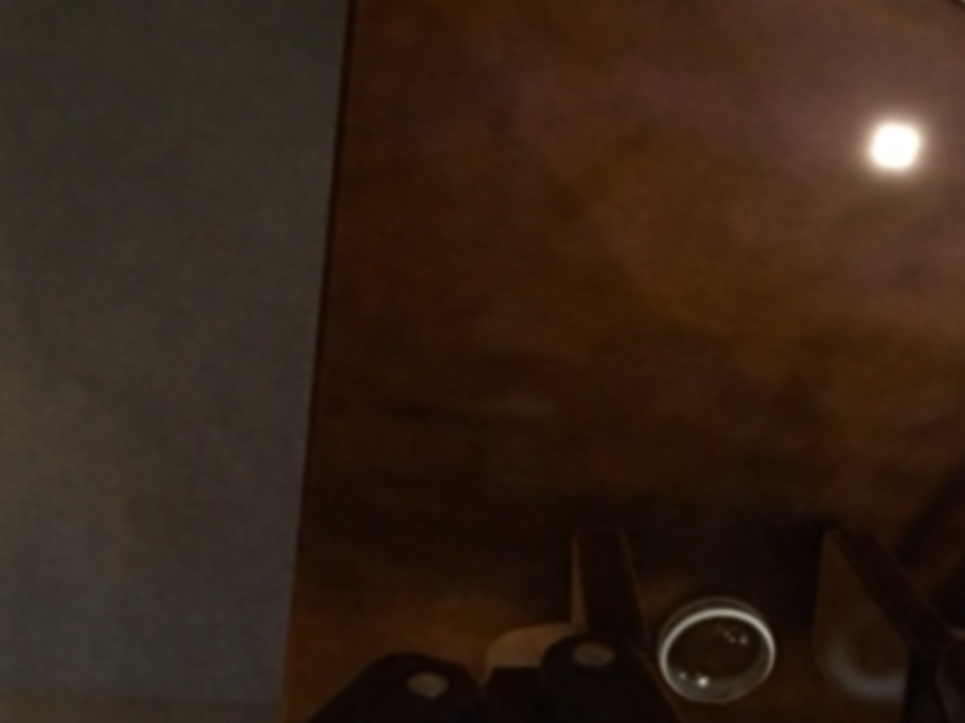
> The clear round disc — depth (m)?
0.17m
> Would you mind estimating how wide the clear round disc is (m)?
0.02m
